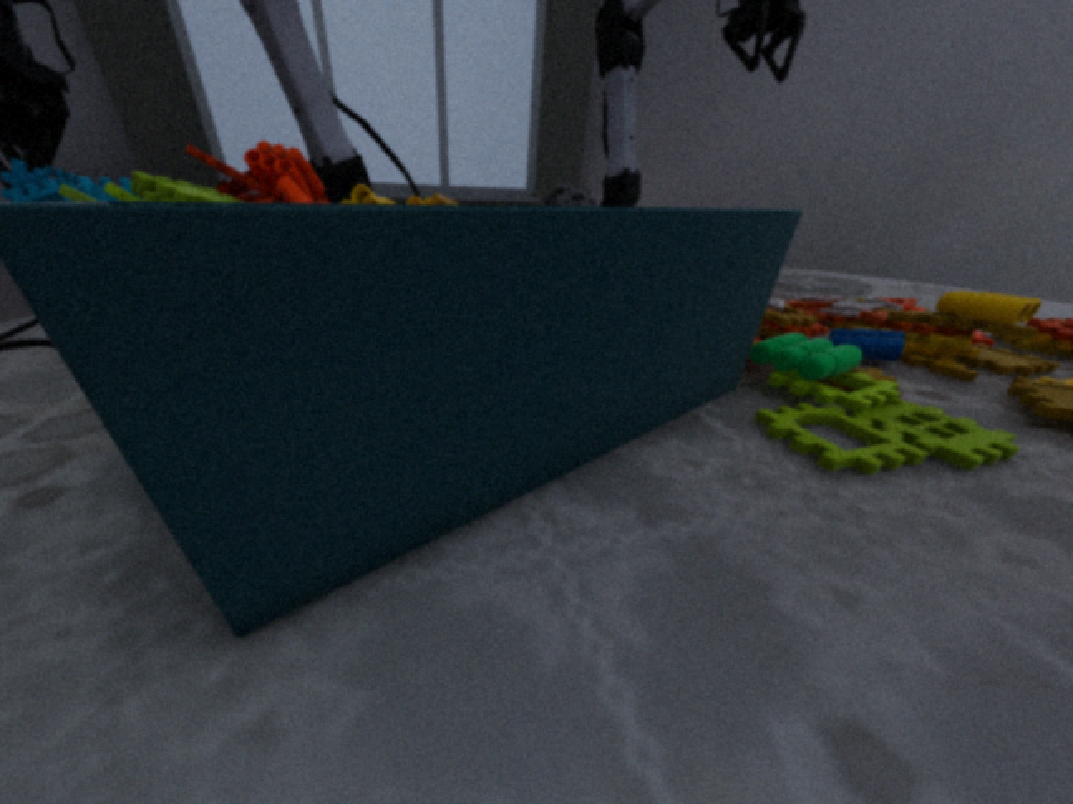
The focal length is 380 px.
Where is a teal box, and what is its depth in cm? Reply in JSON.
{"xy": [528, 353], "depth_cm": 12.0}
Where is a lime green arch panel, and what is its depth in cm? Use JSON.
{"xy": [884, 455], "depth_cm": 17.0}
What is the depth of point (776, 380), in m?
0.23
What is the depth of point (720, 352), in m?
0.21
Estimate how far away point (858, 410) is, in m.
0.20
